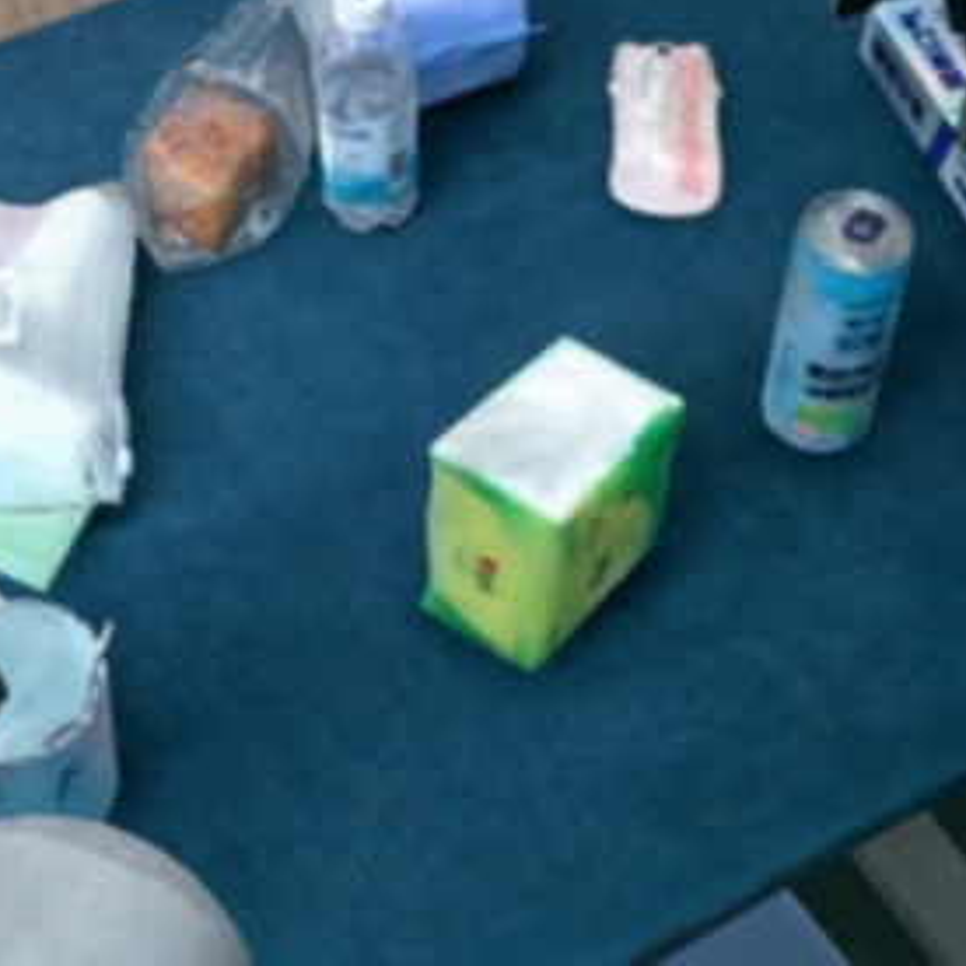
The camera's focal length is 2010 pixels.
[request] For my lab report, what is the width of the clear water bottle near <362, 106>, in cm? Digits only.
[reply] 5.4
[request] How far does the brown bread near <222, 155> sit from the clear water bottle near <362, 106>, in cm? Digits only.
[reply] 9.1
[request] Does the light blue drink can near <813, 386> measure less than 3.9 cm from side to side?
[reply] no
[request] Let me know the depth of the green box near <526, 498>. I need it in cm. Digits only.
[reply] 89.0
[request] Straight-line distance, the light blue drink can near <813, 386> to the translucent plastic bag near <33, 362>, in cm? Digits only.
[reply] 39.8
